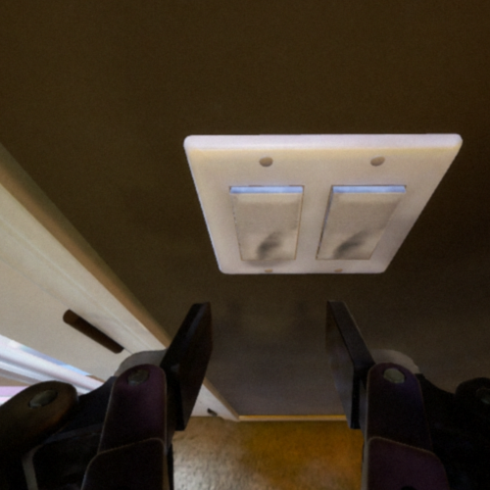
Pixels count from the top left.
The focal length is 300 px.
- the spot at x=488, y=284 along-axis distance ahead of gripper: 11 cm
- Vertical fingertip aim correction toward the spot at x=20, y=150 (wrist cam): Up
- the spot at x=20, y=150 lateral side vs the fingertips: Left
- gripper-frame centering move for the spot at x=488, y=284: 17 cm right and 3 cm down
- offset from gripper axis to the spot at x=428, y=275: 12 cm right and 2 cm down
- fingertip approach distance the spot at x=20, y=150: 2 cm
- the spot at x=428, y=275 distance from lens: 22 cm
